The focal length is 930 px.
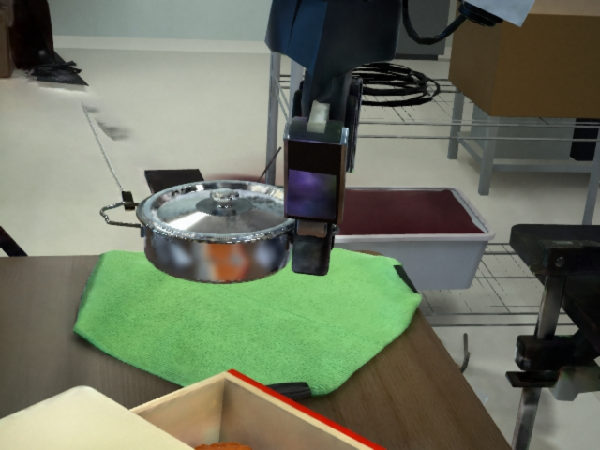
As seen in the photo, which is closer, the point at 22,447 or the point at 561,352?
the point at 22,447

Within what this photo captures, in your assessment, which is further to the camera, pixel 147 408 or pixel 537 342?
pixel 537 342

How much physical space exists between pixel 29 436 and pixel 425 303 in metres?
2.052

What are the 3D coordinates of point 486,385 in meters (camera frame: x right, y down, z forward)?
(0.413, 0.357, 2.056)

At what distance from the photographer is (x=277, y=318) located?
0.780m

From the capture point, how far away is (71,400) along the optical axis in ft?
1.482

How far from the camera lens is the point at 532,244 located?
0.890 meters

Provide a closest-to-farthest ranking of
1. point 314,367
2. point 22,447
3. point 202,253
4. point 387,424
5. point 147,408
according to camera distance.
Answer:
point 22,447, point 147,408, point 202,253, point 387,424, point 314,367

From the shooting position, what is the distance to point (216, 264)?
52.2 cm

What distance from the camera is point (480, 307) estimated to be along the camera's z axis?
95.19 inches

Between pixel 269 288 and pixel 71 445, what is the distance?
42.5 cm

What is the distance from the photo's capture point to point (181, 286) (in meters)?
0.824

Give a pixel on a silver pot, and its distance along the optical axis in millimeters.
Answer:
(165, 246), 528 millimeters

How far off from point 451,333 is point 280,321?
5.118ft

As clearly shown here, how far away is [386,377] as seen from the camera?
0.705 metres

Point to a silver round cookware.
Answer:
(260,202)

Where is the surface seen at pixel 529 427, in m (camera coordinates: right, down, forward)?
(0.207, 0.184, 0.837)

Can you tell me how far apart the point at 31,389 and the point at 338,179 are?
1.021 feet

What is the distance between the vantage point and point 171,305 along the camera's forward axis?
787 mm
